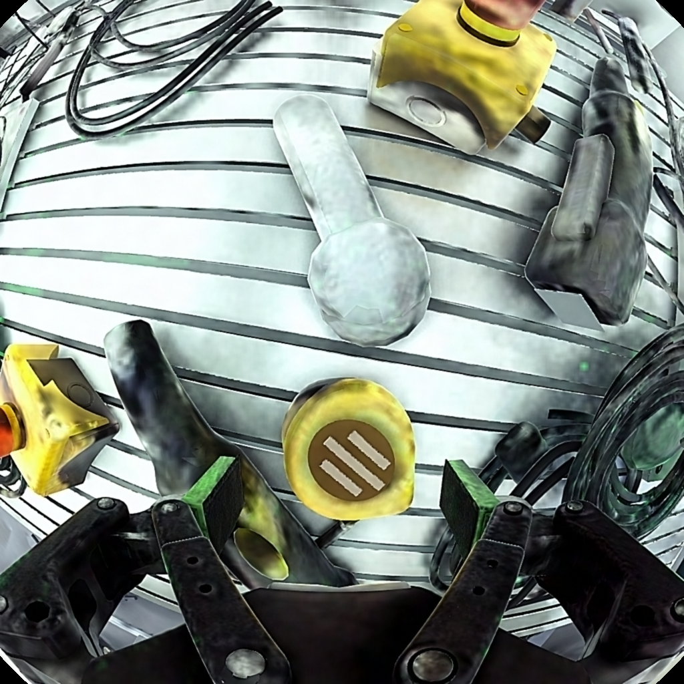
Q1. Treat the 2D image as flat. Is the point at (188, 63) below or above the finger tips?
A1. Above

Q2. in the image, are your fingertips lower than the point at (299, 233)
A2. Yes

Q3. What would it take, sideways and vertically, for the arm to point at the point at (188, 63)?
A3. Left 113 millimetres, then up 260 millimetres

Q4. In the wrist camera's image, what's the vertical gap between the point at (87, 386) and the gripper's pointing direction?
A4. Up 26 millimetres

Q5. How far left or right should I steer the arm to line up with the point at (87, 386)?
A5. Left 164 millimetres

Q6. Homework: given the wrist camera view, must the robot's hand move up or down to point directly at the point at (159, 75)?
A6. Up

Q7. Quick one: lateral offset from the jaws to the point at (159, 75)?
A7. Left 133 millimetres

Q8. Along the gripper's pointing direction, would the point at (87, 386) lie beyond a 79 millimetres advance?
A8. No

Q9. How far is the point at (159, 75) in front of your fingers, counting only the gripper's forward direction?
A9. 34 millimetres

